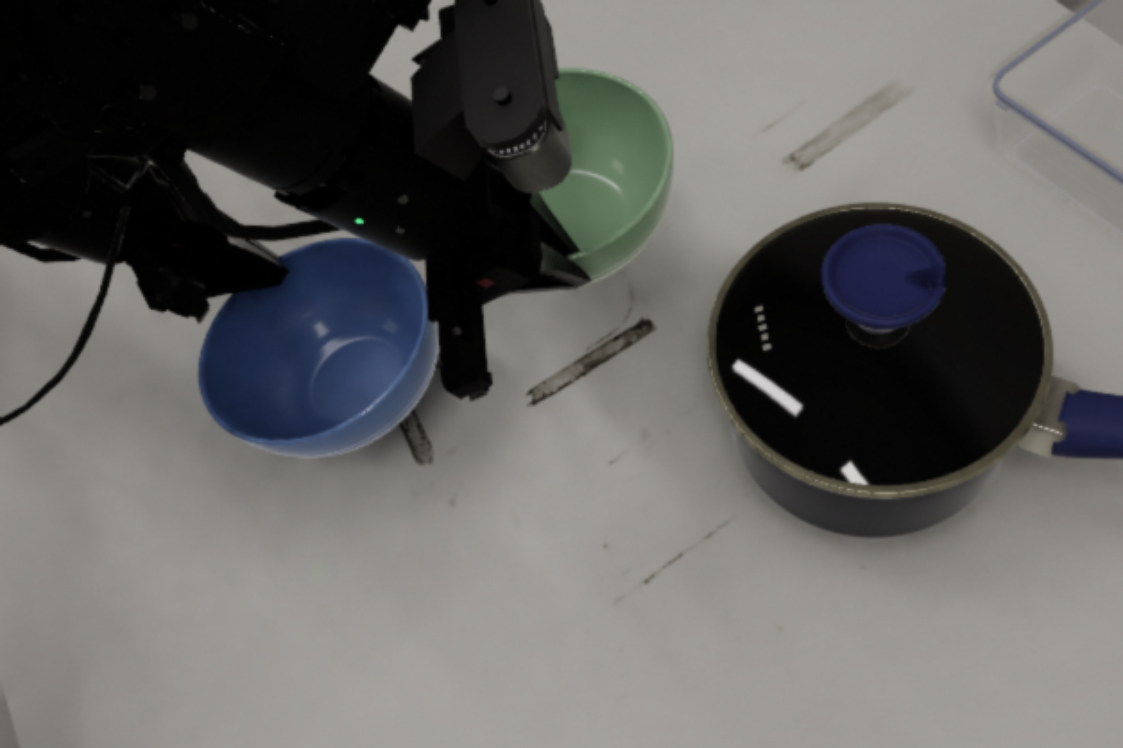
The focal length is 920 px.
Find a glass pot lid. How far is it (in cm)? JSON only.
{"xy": [840, 373], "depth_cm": 43.2}
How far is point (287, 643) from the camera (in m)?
0.504
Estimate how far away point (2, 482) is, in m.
0.574
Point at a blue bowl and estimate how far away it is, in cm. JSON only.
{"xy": [366, 312], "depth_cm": 56.5}
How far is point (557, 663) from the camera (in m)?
0.482
